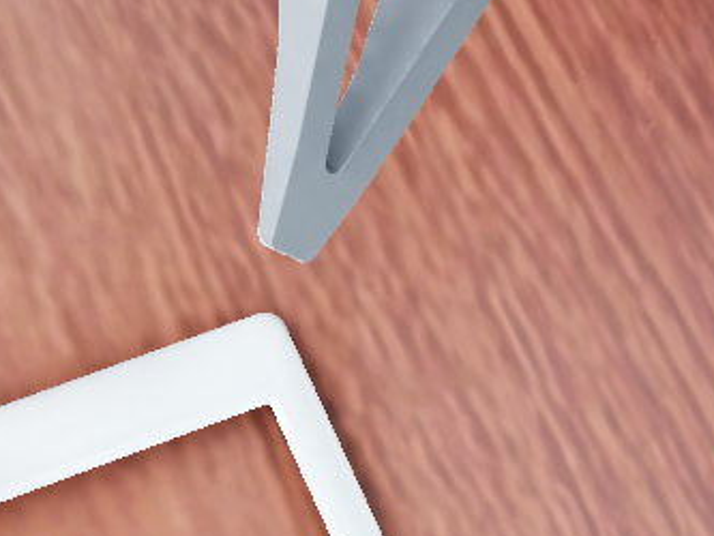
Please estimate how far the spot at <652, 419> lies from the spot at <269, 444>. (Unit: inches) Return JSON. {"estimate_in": 3.1}
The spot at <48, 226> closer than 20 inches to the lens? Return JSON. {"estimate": false}
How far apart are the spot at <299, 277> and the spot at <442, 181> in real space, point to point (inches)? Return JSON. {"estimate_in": 1.5}
